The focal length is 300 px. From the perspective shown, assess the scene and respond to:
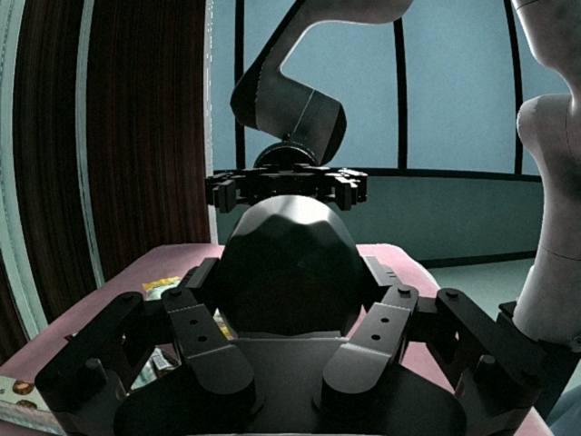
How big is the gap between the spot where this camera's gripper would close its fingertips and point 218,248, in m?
0.712

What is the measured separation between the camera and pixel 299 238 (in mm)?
117

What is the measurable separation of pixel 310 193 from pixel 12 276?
1.813 feet

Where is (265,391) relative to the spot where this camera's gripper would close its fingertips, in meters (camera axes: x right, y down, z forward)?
(-0.006, 0.012, -0.091)

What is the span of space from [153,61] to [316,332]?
981 millimetres

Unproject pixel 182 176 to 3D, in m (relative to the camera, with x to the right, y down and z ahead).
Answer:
(-0.356, -0.136, 0.933)

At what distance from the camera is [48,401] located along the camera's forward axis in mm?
48

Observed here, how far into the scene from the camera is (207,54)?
89.2cm

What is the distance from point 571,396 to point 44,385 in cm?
105.2

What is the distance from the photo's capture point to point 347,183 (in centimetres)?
21.7

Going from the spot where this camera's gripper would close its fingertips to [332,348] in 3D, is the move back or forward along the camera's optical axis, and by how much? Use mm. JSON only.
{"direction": "back", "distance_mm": 75}

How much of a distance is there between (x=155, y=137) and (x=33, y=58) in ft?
1.564

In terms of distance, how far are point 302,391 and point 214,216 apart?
1.007m

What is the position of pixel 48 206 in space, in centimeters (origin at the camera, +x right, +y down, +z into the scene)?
(-54.3, -2.5, 51.8)

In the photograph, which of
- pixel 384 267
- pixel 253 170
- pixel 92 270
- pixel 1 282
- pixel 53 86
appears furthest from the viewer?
pixel 92 270

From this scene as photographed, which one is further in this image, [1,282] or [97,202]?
[97,202]

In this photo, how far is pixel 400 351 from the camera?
0.083 meters

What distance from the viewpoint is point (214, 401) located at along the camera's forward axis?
0.051 metres

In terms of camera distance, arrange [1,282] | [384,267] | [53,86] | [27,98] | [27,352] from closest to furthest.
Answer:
[384,267]
[27,352]
[1,282]
[27,98]
[53,86]

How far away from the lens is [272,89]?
15.60 inches

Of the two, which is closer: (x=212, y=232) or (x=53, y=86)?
(x=53, y=86)

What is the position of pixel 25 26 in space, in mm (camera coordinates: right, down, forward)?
(-517, -373, 331)

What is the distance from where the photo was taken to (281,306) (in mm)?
112

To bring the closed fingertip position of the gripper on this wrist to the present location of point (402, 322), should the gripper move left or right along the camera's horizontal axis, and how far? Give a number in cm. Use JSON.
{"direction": "right", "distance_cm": 3.2}

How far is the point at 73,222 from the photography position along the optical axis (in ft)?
2.127

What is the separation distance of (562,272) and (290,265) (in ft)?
1.489

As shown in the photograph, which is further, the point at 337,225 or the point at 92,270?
the point at 92,270
